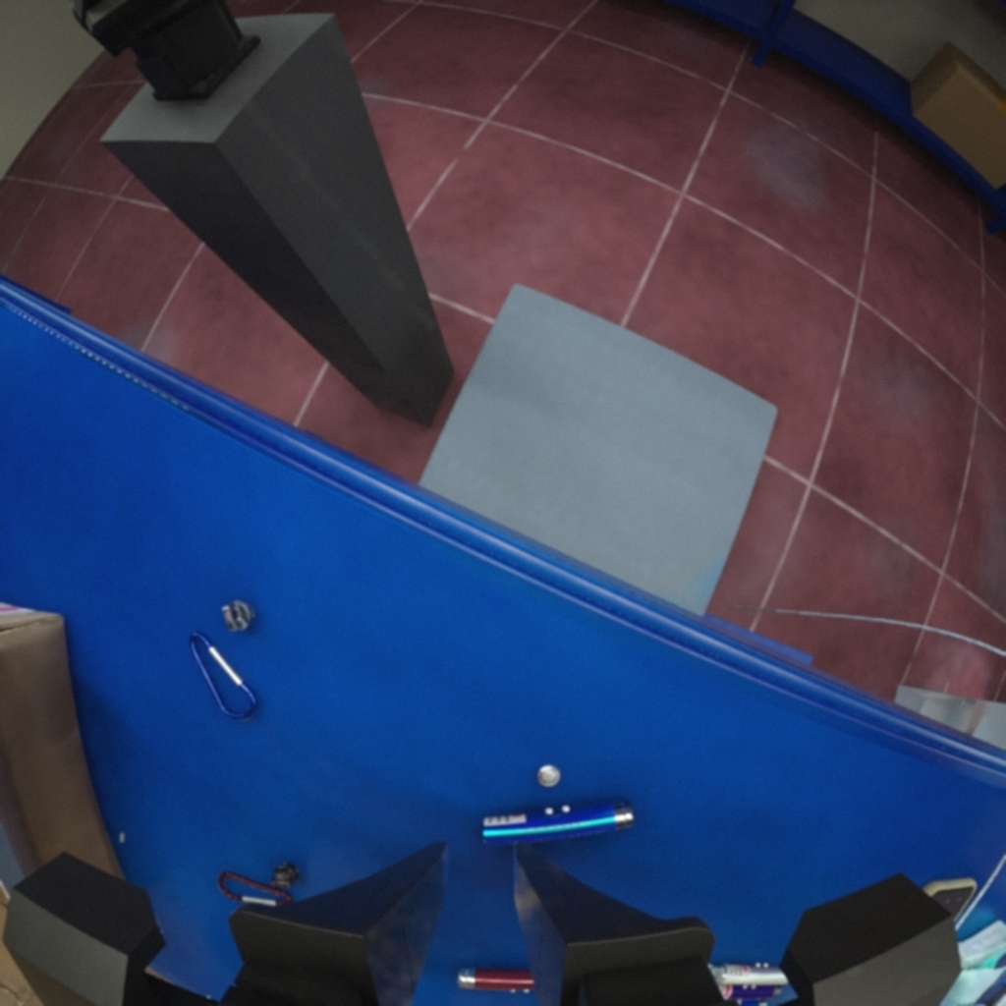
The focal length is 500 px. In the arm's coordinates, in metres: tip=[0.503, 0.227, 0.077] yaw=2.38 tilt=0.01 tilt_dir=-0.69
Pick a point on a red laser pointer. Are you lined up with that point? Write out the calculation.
Red laser pointer: pixel (486, 980)
Going straight down, the gripper lands at: (487, 773)
Offset right in the picture ≈ -0.001 m
Offset up in the picture ≈ -0.128 m
Picture right, in the arm's axes = (cos(yaw), sin(yaw)) = (cos(2.38), sin(2.38)) = (-0.724, 0.690)
Picture up, in the arm's axes = (-sin(yaw), cos(yaw)) = (-0.690, -0.724)
Move = offset right × picture right + offset up × picture up = -0.001 × (-0.724, 0.690) + (-0.128) × (-0.690, -0.724) = (0.089, 0.092) m
Goal = tip + move = (0.503, 0.227) + (0.089, 0.092) = (0.592, 0.319) m
Length of the move = √(0.089² + 0.092²) = 0.128 m
Lined up (within 0.02 m)? 0.128 ≥ 0.02, so no
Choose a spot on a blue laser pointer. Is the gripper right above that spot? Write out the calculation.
Blue laser pointer: pixel (606, 818)
Going straight down, the gripper lands at: (487, 773)
Offset right in the picture ≈ 0.049 m
Offset up in the picture ≈ -0.018 m
Picture right, in the arm's axes = (cos(yaw), sin(yaw)) = (cos(2.38), sin(2.38)) = (-0.724, 0.690)
Picture up, in the arm's axes = (-sin(yaw), cos(yaw)) = (-0.690, -0.724)
Move = offset right × picture right + offset up × picture up = 0.049 × (-0.724, 0.690) + (-0.018) × (-0.690, -0.724) = (-0.023, 0.047) m
Goal = tip + move = (0.503, 0.227) + (-0.023, 0.047) = (0.480, 0.274) m
Length of the move = √((-0.023)² + 0.047²) = 0.052 m
Lined up (within 0.02 m)? 0.052 ≥ 0.02, so no
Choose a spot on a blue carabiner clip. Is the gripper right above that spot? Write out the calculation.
Blue carabiner clip: pixel (214, 694)
Going straight down, the gripper lands at: (487, 773)
Offset right in the picture ≈ -0.122 m
Offset up in the picture ≈ 0.026 m
Picture right, in the arm's axes = (cos(yaw), sin(yaw)) = (cos(2.38), sin(2.38)) = (-0.724, 0.690)
Picture up, in the arm's axes = (-sin(yaw), cos(yaw)) = (-0.690, -0.724)
Move = offset right × picture right + offset up × picture up = -0.122 × (-0.724, 0.690) + 0.026 × (-0.690, -0.724) = (0.070, -0.103) m
Goal = tip + move = (0.503, 0.227) + (0.070, -0.103) = (0.573, 0.124) m
Length of the move = √(0.070² + (-0.103)²) = 0.125 m
Lined up (within 0.02 m)? 0.125 ≥ 0.02, so no
